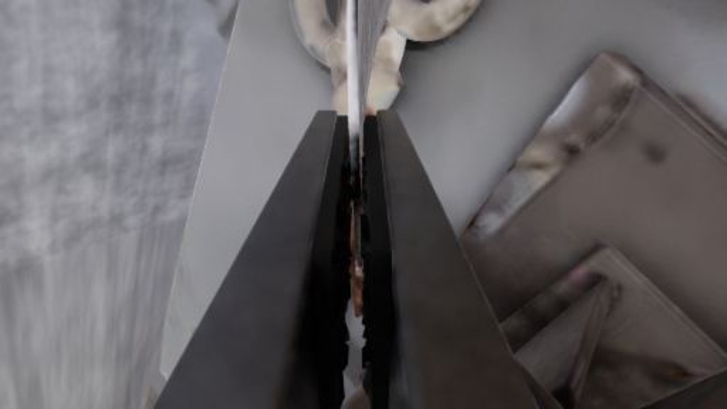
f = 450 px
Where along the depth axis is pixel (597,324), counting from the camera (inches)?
4.9 inches
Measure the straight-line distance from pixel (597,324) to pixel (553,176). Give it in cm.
5.3 centimetres
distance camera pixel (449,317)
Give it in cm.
3.3 centimetres
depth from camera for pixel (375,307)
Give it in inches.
1.7 inches
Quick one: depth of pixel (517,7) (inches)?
6.2 inches
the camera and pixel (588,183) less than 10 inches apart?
yes
